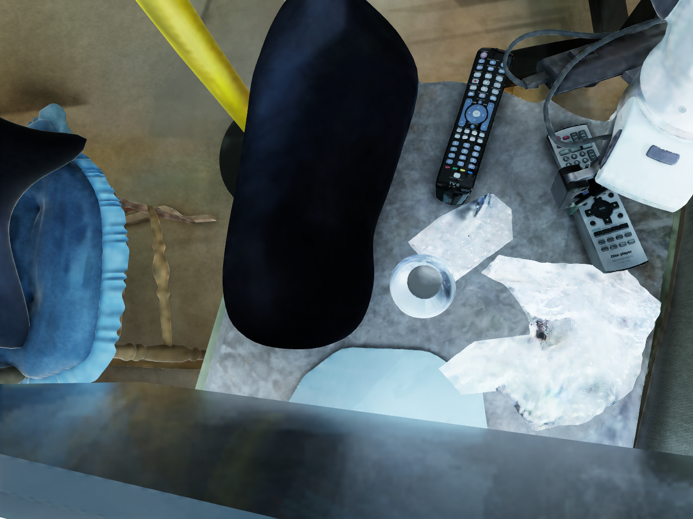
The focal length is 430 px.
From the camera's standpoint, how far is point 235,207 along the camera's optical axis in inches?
18.15

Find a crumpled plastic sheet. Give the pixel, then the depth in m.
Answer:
(571,378), 0.500 m

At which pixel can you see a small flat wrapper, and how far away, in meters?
(488, 228), 0.555 meters

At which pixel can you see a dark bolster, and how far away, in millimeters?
[311,124], 441 millimeters

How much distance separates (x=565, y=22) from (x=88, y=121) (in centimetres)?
141.2

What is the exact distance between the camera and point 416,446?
0.25 metres

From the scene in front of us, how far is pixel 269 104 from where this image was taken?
45.2 centimetres

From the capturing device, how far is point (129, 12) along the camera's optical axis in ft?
4.49

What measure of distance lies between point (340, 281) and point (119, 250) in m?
0.50

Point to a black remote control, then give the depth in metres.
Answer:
(457, 171), 0.550 metres

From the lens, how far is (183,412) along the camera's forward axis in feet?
0.84

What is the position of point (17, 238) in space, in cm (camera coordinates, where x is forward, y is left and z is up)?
(76.3, 58.1, 3.8)

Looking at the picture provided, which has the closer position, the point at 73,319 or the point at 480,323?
the point at 480,323

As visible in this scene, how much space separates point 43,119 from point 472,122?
0.80 metres

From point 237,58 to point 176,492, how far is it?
137.0 centimetres

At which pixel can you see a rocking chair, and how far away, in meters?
[193,359], 1.019 meters

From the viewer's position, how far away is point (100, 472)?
134 millimetres

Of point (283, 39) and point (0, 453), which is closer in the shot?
point (0, 453)

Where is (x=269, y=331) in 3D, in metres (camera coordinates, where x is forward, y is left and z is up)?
(0.439, 0.078, -0.073)

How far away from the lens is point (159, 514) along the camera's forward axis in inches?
4.95

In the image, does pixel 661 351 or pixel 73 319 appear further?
pixel 73 319

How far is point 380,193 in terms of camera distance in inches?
19.46
